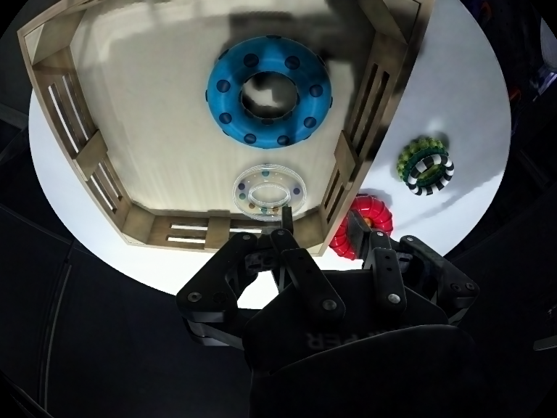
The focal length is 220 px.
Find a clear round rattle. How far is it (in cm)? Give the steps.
Location: (284, 175)
Edges: (232, 193), (306, 193)
Size in pixels = 306 - 232 = 74 px
Real size ≈ 8.1 cm
Distance from the camera = focal length × real size / size in pixels = 220 × 8.1 / 74 = 24.1 cm
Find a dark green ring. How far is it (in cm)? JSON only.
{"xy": [408, 167], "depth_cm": 21.0}
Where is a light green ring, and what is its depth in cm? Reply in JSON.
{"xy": [432, 144], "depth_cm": 19.3}
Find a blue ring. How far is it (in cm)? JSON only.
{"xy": [264, 56], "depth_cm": 12.2}
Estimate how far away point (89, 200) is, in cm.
27.3
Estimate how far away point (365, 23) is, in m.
0.118
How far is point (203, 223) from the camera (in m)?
0.301
